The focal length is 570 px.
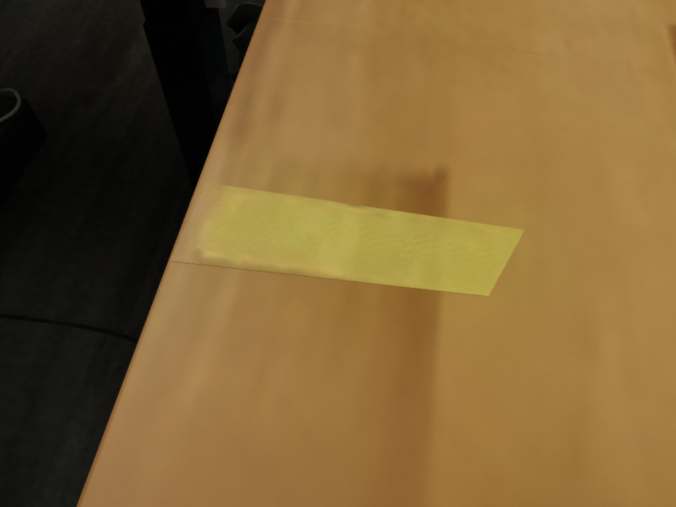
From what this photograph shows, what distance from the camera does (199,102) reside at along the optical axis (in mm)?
646

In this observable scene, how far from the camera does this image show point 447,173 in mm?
168

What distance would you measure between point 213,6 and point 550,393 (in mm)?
409

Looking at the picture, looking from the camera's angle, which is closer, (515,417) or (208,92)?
(515,417)

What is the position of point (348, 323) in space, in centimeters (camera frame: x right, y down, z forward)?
(0.3, 1.7, 14.1)

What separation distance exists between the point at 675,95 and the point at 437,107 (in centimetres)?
8.1

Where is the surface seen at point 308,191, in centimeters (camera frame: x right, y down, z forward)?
(-0.8, -1.8, 16.2)

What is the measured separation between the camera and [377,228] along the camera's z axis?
156 mm

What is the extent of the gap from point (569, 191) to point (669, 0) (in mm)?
111

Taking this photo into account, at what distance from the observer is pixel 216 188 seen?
16.2 cm

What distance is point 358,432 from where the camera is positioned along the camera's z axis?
0.127 meters

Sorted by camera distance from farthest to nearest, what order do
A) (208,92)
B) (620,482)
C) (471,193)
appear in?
(208,92) → (471,193) → (620,482)

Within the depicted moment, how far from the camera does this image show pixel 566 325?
0.142 m

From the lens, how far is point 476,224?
158mm

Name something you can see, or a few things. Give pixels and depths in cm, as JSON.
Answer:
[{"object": "yellow tape", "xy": [354, 251], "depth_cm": 15.2}]

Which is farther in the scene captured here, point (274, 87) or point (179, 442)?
point (274, 87)

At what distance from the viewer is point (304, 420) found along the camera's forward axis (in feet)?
0.420

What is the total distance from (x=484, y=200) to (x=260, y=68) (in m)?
0.086
